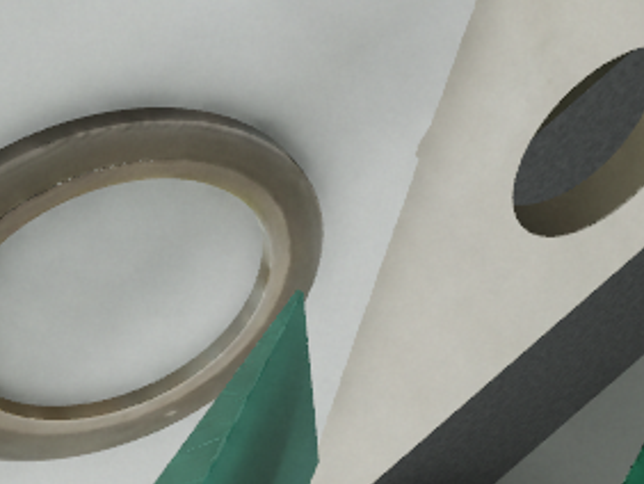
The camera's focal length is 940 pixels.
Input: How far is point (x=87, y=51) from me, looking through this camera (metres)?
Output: 0.186m
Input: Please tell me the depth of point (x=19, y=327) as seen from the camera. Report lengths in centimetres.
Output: 22.5cm
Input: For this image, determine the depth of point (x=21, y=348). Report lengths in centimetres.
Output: 23.0cm
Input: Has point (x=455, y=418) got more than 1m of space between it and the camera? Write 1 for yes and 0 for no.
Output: 1
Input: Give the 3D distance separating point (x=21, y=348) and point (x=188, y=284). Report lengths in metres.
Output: 0.042m
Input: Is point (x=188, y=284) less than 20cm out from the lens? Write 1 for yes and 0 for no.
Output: 0
